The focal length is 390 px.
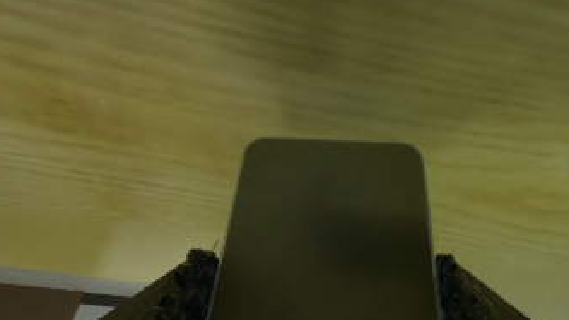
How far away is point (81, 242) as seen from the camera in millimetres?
258

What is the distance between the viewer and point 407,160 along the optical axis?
10.0 cm

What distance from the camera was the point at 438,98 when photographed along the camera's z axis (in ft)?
0.391

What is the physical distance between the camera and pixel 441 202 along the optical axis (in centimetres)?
17.3

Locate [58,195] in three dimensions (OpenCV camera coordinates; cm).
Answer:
(-10.6, 1.6, 20.9)

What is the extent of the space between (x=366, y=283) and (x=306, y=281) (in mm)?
13

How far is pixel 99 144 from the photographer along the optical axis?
16.7cm

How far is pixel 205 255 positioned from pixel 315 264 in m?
0.025

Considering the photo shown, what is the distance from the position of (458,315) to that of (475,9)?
0.237ft

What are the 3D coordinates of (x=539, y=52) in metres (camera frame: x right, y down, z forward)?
(0.072, -0.030, 0.099)

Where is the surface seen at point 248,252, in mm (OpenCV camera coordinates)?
(-7, 20, 93)

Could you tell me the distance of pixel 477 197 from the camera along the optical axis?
165mm

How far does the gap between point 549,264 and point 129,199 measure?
0.232m

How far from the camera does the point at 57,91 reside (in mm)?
142

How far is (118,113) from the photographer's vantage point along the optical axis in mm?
148

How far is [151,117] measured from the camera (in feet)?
0.484
